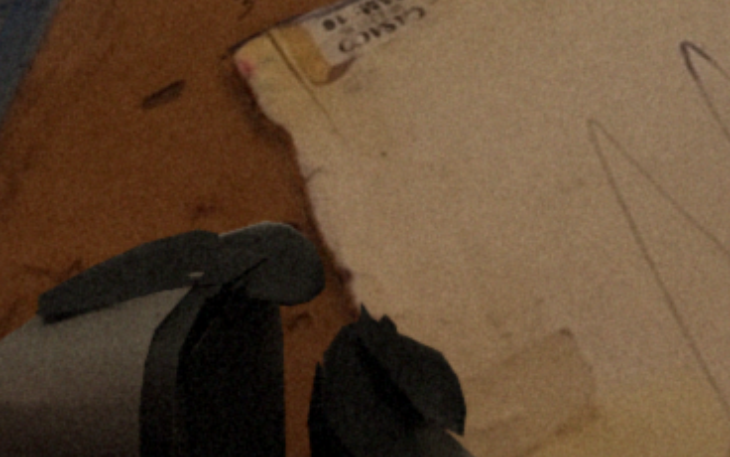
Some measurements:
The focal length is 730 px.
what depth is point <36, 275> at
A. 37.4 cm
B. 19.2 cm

B. 19.2 cm

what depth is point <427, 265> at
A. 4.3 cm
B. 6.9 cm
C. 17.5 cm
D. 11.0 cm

C. 17.5 cm

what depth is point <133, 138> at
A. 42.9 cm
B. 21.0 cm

B. 21.0 cm

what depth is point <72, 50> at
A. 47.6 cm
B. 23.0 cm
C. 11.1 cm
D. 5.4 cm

B. 23.0 cm

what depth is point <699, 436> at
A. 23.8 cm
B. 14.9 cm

B. 14.9 cm

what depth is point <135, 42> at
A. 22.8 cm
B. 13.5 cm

A. 22.8 cm

